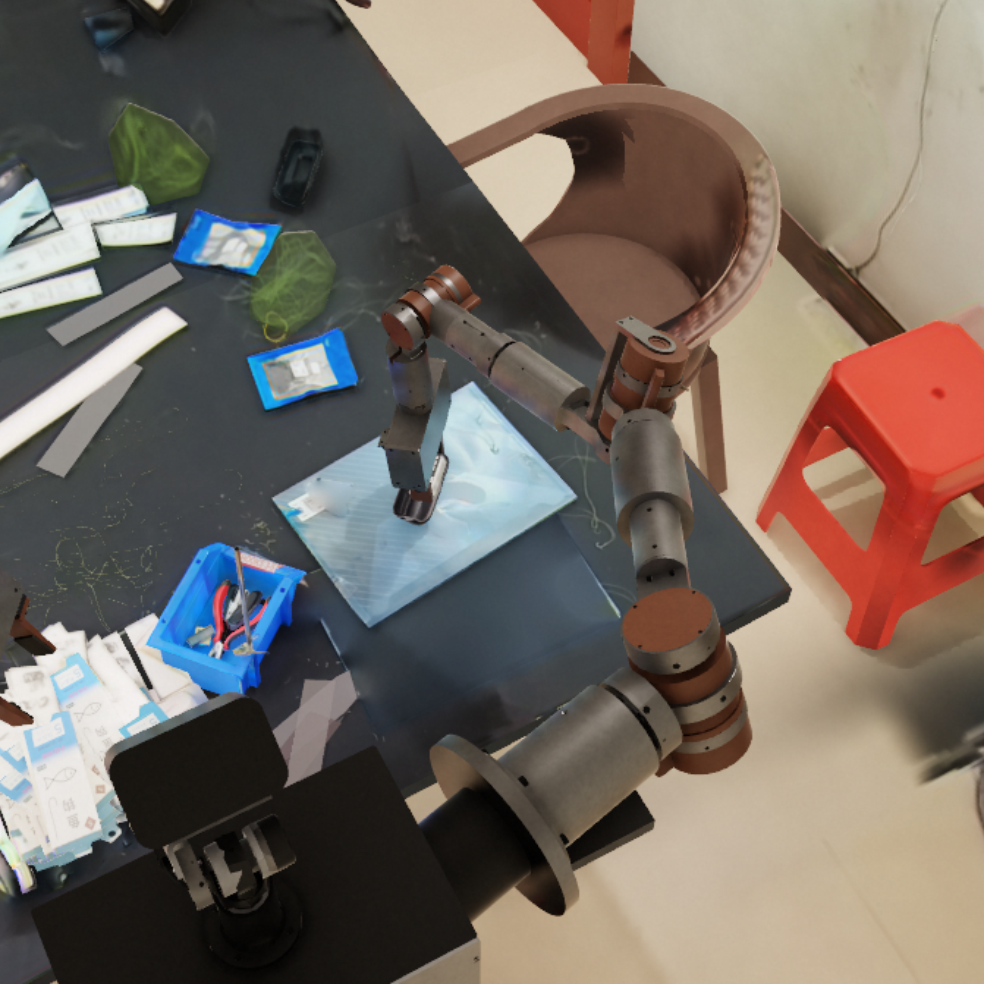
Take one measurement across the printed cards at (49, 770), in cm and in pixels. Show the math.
Actual size: about 5.8 cm
Opposite edges: (31, 776), (83, 761)
Apparent size = sqrt((83 - 31)^2 + (776 - 761)^2) = 54 px
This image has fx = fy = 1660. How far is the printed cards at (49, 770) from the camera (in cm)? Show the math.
Depth = focal length * actual size / apparent size = 1660 * 5.8 / 54 = 178.3 cm
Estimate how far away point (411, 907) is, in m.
1.247
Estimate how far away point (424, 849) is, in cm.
127.4
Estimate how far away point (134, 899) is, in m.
1.244
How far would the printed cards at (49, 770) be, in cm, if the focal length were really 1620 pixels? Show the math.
Depth = focal length * actual size / apparent size = 1620 * 5.8 / 54 = 174.0 cm
